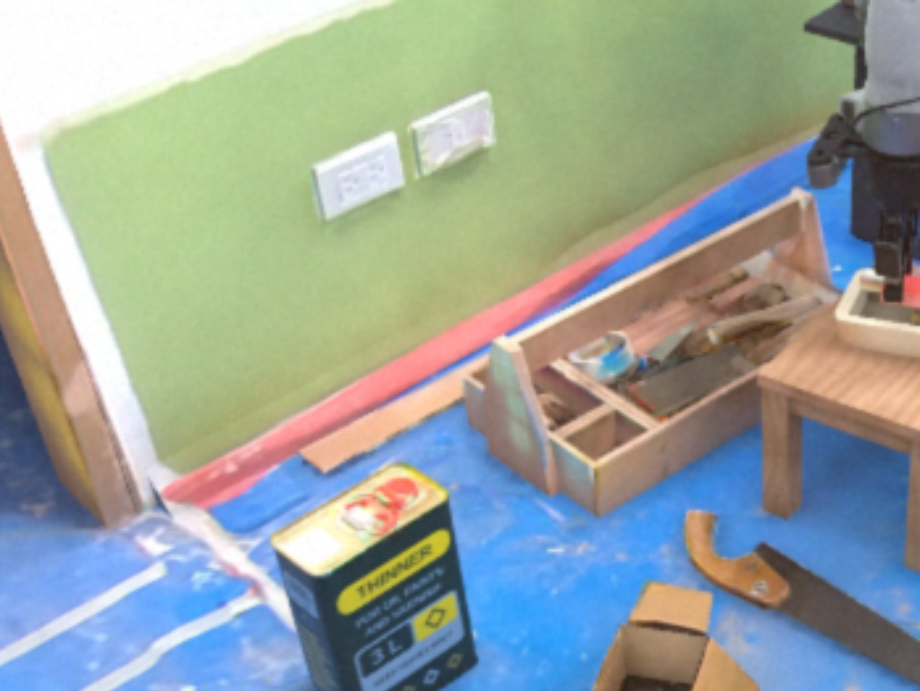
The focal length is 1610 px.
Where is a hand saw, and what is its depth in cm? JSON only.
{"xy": [745, 576], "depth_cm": 181.2}
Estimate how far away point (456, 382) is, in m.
2.138
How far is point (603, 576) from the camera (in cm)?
185.1
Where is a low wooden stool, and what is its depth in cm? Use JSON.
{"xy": [884, 405], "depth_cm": 173.1}
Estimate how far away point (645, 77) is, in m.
2.265
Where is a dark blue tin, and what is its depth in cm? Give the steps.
Location: (369, 616)
Edges: (294, 625), (462, 578)
Apparent size = sqrt((462 - 294)**2 + (625 - 578)**2) = 174 px
Real size ~ 17.6 cm
Depth = focal length * real size / apparent size = 1610 * 17.6 / 174 = 162.9 cm
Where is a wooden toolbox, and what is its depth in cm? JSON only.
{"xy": [787, 227], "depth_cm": 211.0}
